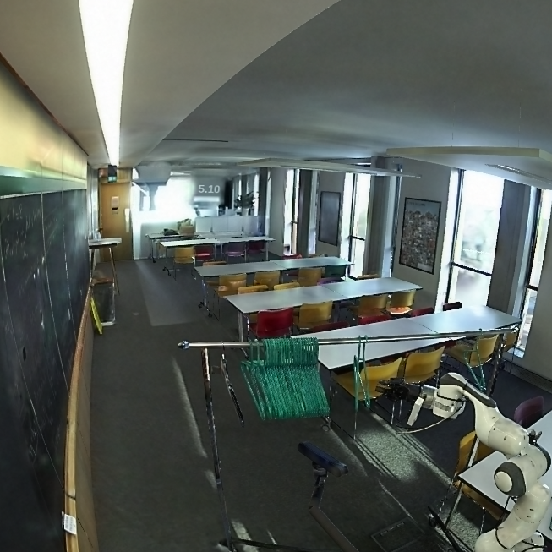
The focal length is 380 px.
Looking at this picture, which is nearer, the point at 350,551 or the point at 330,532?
the point at 350,551

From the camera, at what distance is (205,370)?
1430 mm

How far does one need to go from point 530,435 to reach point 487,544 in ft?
1.303

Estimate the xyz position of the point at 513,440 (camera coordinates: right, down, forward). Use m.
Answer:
(0.680, 0.481, 0.882)

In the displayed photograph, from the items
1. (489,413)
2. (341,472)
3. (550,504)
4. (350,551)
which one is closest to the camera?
(350,551)

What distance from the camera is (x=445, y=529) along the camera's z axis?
1.896m

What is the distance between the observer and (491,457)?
5.965ft

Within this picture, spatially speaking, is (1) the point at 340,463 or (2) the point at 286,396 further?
(2) the point at 286,396

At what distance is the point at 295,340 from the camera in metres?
1.446

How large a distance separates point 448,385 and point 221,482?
1094mm

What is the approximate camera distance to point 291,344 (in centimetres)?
143.4

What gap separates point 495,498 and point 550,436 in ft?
2.701

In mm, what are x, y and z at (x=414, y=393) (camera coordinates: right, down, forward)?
(515, 442, 1317)

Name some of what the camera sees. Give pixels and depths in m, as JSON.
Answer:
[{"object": "clothes rack", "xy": [210, 412], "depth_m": 1.473}]

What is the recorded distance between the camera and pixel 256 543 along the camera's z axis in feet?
6.352

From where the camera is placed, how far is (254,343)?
1431 mm

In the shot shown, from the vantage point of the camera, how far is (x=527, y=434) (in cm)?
88.6

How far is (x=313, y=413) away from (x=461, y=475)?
44.36 inches
